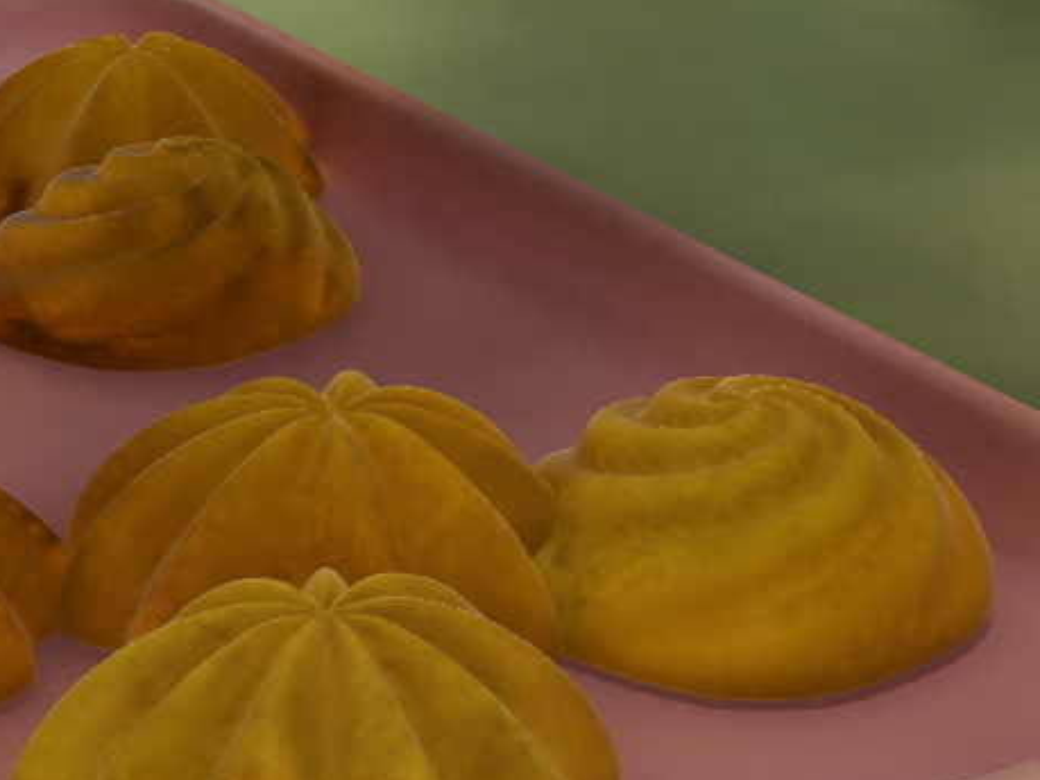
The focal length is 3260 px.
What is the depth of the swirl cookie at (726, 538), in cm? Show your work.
Actual size ≈ 3.5 cm
Endpoints: (550, 538), (985, 538)
Apparent size = 985 − 550 = 435 px
Distance from the camera = focal length × actual size / apparent size = 3260 × 3.5 / 435 = 26.2 cm
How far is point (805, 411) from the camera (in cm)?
26.6
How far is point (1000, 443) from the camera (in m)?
0.28
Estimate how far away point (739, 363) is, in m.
0.31
